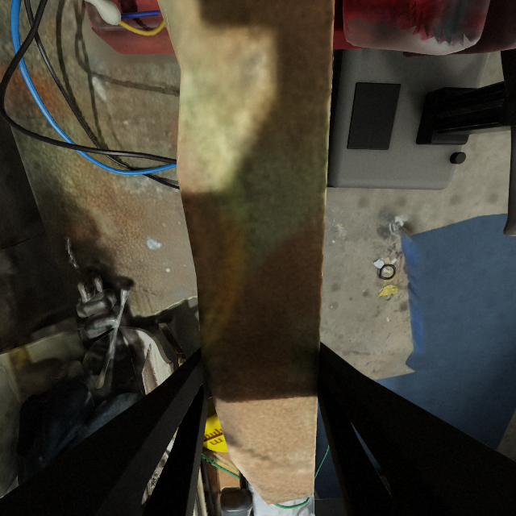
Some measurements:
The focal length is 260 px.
how about the black wire near (22, 50), up or down from the gripper's centerline in the gripper cam?
up
For this image, determine the depth of the black wire near (22, 50). Report lengths in inches.
5.8
What planar nudge makes the fingers point straight at the long blue wire near (51, 120), in inches? Positive means right and up.
-5.7, +4.0
How much more forward travel do the fingers need to be level with the long blue wire near (51, 120), in inches?
4.8
The black wire near (22, 50) is to the right of the end effector, true? Reply YES or NO.
NO
